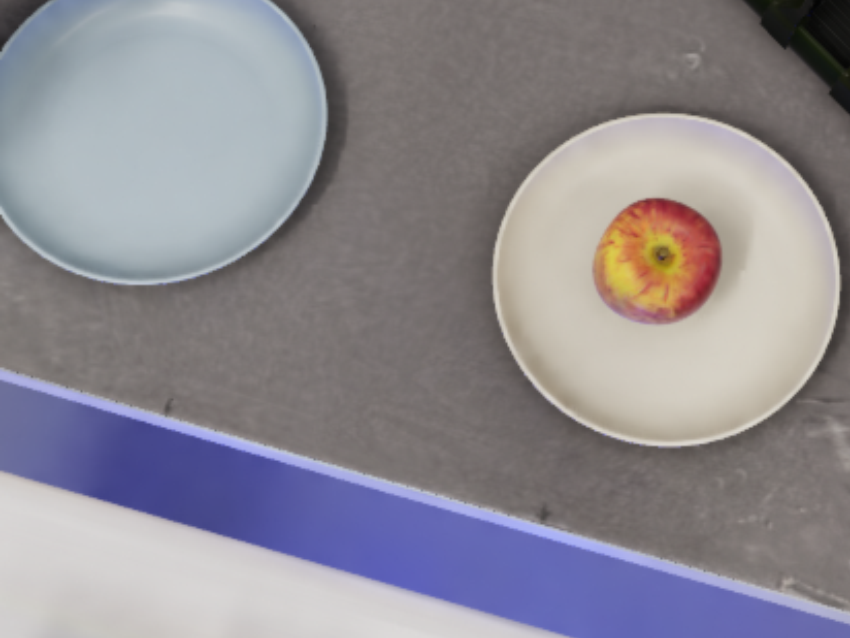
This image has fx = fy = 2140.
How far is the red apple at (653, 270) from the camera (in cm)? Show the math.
Physical span ≈ 7.1 cm
Opposite edges: (629, 319), (686, 205)
Span in pixels = √((686 − 629)² + (319 − 205)²) = 127 px
Depth = focal length × physical span / span in pixels = 2140 × 7.1 / 127 = 119.6 cm
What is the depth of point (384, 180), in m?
1.24
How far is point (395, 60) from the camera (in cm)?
126.9
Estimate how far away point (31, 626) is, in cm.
114.6
